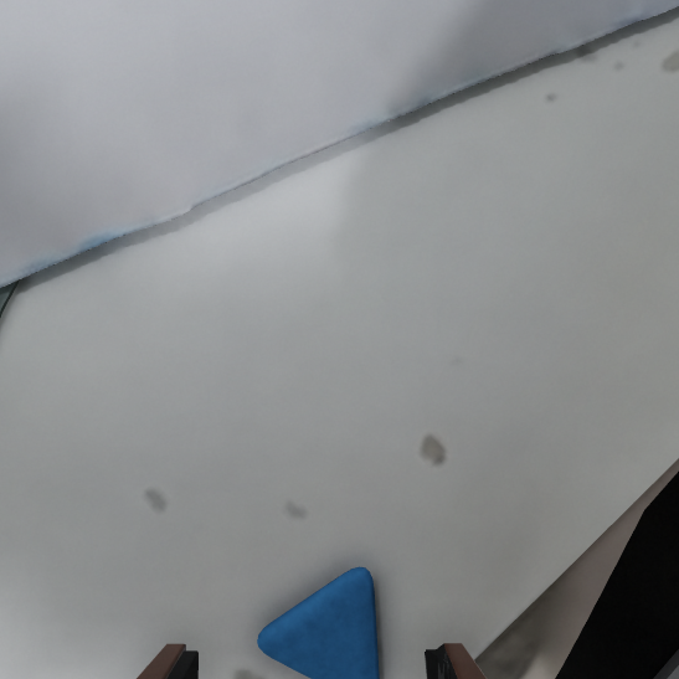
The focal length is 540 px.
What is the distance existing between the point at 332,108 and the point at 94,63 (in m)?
0.066

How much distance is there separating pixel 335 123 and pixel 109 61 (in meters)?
0.064

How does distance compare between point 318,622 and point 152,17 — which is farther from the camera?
point 152,17

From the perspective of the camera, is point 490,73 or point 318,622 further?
point 490,73

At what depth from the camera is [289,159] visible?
150 mm

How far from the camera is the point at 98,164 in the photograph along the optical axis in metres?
0.149

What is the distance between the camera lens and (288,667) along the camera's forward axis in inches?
5.29

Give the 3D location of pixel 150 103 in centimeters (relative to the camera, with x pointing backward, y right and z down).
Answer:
(-15.1, -5.2, -6.4)

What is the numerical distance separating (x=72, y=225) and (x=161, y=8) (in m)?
0.065

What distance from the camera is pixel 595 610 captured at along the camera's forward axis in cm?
61.5

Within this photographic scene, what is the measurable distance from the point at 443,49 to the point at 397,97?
19 mm

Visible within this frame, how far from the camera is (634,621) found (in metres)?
0.614

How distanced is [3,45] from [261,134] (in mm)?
75

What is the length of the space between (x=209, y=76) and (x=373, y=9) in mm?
49

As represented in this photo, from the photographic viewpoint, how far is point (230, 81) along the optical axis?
0.500 ft

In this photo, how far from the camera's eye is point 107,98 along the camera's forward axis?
0.151 meters

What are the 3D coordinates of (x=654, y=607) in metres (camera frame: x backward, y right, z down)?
(-0.617, 0.363, 0.310)

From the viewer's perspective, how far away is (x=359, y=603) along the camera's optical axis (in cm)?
13.4

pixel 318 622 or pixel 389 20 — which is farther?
pixel 389 20

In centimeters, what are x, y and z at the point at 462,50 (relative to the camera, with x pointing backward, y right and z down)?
(-15.5, 3.4, -8.0)

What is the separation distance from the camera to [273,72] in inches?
6.03
